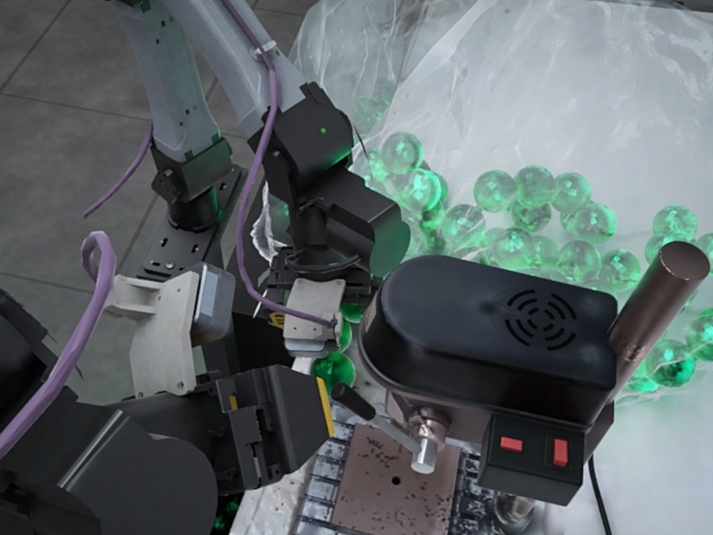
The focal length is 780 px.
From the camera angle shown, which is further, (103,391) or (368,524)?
(103,391)

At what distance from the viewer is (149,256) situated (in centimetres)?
96.4

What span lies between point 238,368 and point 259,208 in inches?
11.87

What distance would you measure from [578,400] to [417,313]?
0.390 feet

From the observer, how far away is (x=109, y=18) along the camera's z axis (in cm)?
248.8

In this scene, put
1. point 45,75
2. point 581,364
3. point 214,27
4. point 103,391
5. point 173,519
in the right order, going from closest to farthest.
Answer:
1. point 173,519
2. point 581,364
3. point 214,27
4. point 103,391
5. point 45,75

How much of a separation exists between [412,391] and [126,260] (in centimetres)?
148.5

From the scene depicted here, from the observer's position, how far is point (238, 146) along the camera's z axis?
2.156 meters

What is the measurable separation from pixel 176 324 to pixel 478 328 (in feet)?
0.660

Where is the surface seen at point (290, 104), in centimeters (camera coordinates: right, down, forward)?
(-5.8, -14.4, 68.1)

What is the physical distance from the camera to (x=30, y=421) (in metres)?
0.272

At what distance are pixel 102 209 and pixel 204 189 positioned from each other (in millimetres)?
1186

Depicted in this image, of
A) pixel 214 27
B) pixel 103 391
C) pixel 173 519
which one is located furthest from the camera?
pixel 103 391

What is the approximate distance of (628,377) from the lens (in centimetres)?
53.2

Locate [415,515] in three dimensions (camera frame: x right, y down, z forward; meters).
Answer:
(0.057, 0.244, 0.767)

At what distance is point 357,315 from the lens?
904 millimetres

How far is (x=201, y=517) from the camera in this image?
0.327 meters

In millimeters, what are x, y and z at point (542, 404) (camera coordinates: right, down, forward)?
(125, 92, 528)

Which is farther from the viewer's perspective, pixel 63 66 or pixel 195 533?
pixel 63 66

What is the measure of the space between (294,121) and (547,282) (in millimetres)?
270

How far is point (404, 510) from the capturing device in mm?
769

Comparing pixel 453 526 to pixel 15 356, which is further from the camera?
pixel 453 526

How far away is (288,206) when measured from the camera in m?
0.748
